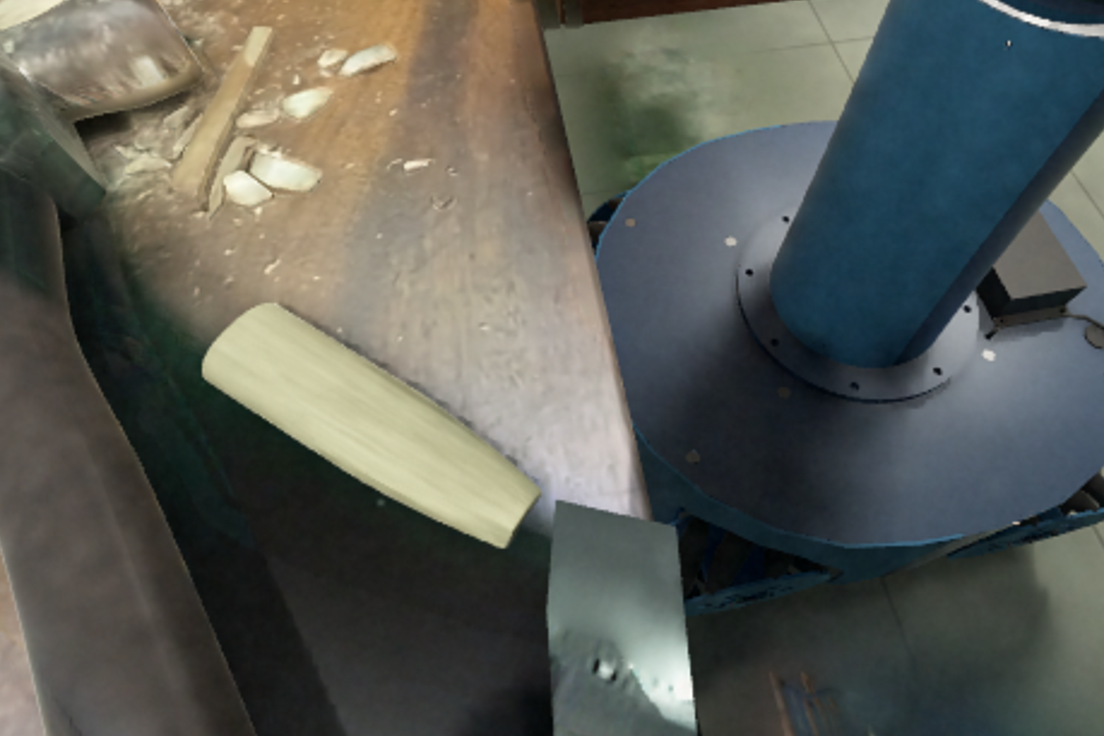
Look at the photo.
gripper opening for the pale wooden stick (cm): 2.5
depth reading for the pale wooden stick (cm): 16.0
